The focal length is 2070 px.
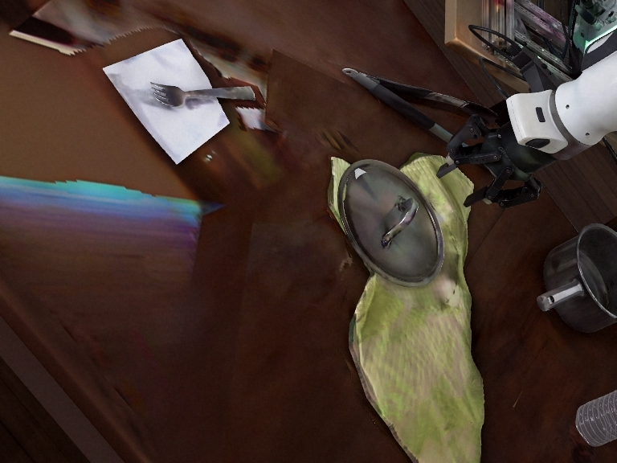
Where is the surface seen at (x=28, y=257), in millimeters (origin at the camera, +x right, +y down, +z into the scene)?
(-322, 30, 2388)

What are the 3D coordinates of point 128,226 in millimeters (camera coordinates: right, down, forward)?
(-219, -6, 2519)

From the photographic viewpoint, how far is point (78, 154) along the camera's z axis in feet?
8.229

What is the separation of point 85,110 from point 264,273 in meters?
0.317

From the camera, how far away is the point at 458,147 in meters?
2.737

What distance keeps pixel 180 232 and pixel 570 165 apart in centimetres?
223.2

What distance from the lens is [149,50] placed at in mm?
2662

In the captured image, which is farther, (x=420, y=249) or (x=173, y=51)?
(x=420, y=249)

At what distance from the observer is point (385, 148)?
2.935 metres

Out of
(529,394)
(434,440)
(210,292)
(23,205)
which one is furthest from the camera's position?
(529,394)

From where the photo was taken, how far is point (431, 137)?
3.021 meters

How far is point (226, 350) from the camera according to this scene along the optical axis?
2554 mm

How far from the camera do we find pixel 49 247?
7.926 ft

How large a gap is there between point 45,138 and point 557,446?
912 millimetres

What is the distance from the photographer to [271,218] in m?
2.707

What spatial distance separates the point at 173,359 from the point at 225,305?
130 mm

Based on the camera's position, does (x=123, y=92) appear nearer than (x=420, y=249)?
Yes

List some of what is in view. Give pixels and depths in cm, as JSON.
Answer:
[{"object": "steel pot lid", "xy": [394, 214], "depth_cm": 286.2}, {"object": "yellow green towel", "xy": [409, 358], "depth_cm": 275.5}, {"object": "napkin", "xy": [189, 128], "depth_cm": 266.1}, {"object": "fork", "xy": [173, 98], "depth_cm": 266.0}]
